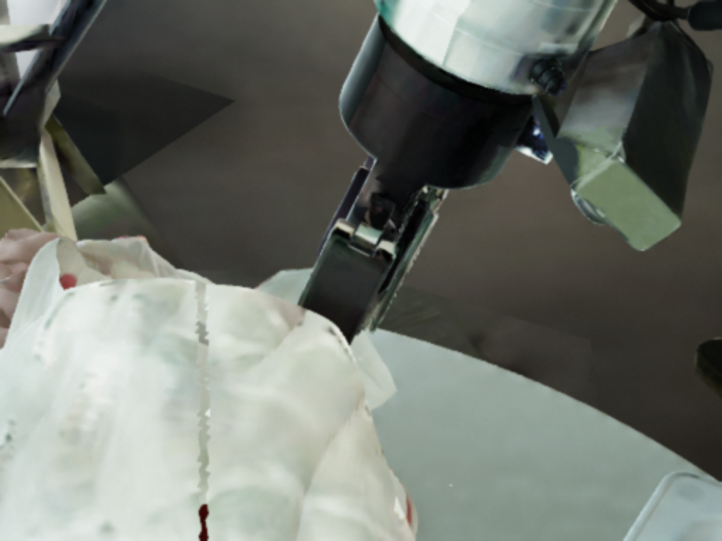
Query: distance camera the spot at pixel (401,521)
Answer in centimetres. Reply in plain English.
Result: Looks like 59.9 cm.
Query: How far apart are the spot at pixel (302,505) and the spot at pixel (47,347) in real space, point to point? Answer in centimetres. Reply in plain English.
Result: Somewhere around 12.2 cm.
Query: Tell me how far it is between the spot at pixel (371,513) and the spot at pixel (484,51). Answer in centimetres. Reply in plain English.
Result: Best guess: 18.3 cm.
Query: In this picture, how far from the camera is the spot at pixel (302,505)? Answer in centimetres. Reply in plain English.
Result: Its depth is about 58.8 cm.
Query: Please verify whether the lens is less than 100 cm from the spot at pixel (319,447).
Result: yes
Query: Check: the spot at pixel (47,347) nearer than 80 cm to camera?
Result: yes
